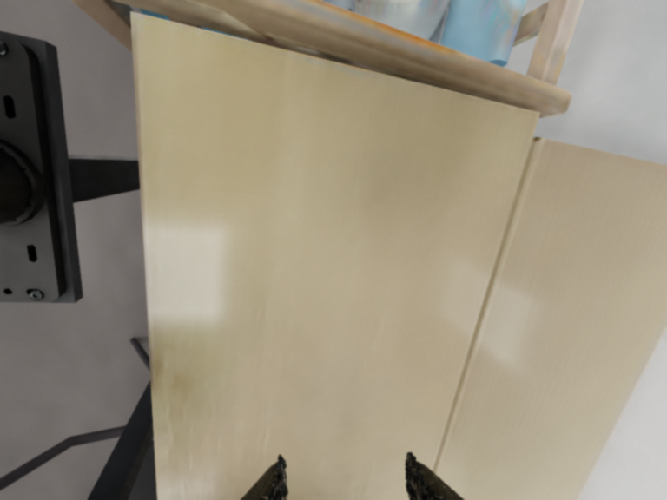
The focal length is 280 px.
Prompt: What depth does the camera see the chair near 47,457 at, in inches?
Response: 22.6 in.

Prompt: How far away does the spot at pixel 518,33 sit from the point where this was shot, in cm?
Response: 38.5 cm.

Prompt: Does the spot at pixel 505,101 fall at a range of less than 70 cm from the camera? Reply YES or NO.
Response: YES.

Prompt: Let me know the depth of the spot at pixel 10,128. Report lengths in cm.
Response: 20.2 cm.

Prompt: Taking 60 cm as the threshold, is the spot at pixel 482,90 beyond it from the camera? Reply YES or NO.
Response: NO.

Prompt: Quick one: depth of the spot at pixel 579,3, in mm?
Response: 320 mm.

